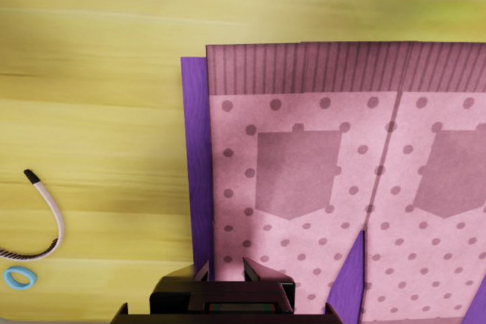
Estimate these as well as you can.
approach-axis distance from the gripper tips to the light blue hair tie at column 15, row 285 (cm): 12
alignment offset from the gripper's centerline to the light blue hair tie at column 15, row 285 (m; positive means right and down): [-0.33, 0.11]
